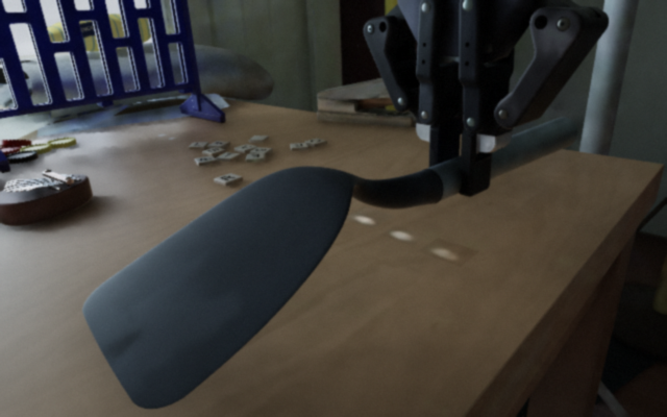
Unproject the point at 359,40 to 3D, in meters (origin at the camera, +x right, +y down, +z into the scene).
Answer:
(0.083, -0.545, 1.489)

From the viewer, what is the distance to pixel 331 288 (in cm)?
24.6

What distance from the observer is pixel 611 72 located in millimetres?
629

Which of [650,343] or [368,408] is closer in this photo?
[368,408]

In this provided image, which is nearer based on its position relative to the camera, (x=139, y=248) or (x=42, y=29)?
(x=139, y=248)

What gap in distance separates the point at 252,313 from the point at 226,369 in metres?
0.053

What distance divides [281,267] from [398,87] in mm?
153

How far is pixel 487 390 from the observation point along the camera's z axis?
17.8 centimetres

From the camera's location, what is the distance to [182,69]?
0.636 m

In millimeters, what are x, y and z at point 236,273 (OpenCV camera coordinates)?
(-37, 24, 172)

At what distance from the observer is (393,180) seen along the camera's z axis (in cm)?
23.6

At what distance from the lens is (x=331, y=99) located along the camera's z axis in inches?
23.84

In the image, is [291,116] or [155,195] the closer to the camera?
[155,195]

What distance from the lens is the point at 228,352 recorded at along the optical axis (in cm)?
14.5

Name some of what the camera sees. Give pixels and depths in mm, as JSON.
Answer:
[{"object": "spatula", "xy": [251, 237], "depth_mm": 187}, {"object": "round wooden kalimba", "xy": [33, 202], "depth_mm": 337}]

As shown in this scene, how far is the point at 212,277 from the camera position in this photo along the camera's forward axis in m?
0.175

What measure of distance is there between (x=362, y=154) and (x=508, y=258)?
0.232m
